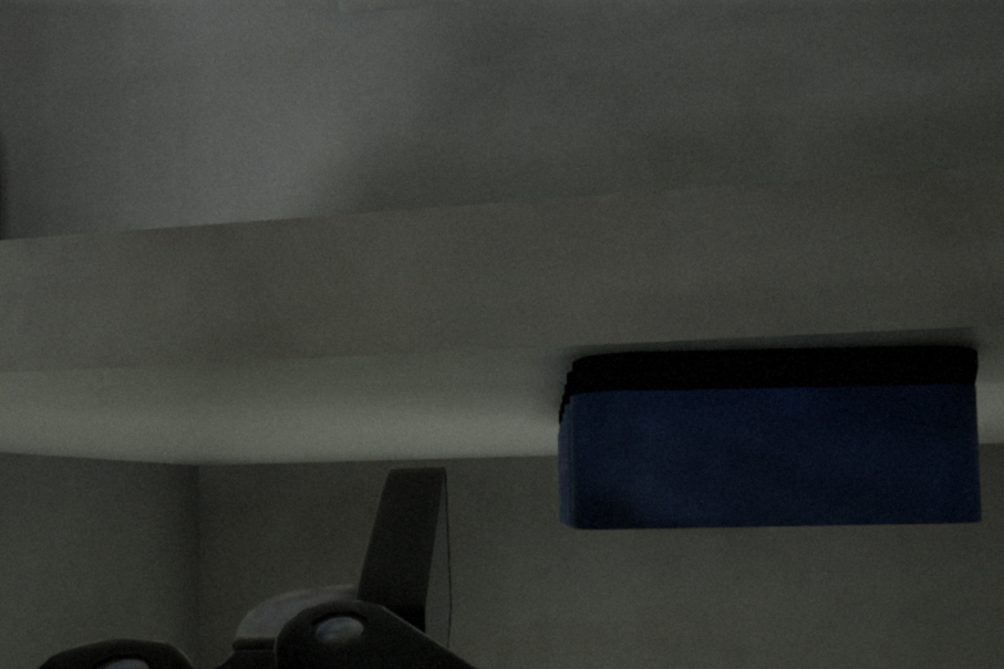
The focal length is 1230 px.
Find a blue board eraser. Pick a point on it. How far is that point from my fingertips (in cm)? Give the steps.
Where the fingertips would meet: at (762, 486), depth ≈ 17.0 cm
Blue board eraser: at (660, 427), depth ≈ 15.3 cm
Ahead = object depth - fingertip depth = 15.3 - 17.0 = -1.7 cm
Right of the fingertips ≈ -1.6 cm
Down from the fingertips ≈ -0.8 cm
Distance = √(ahead² + right² + down²) = √((-1.7)² + (-1.6)² + (-0.8)²) = 2.5 cm
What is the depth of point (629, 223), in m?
0.146
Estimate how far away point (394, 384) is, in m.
0.188
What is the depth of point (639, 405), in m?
0.153
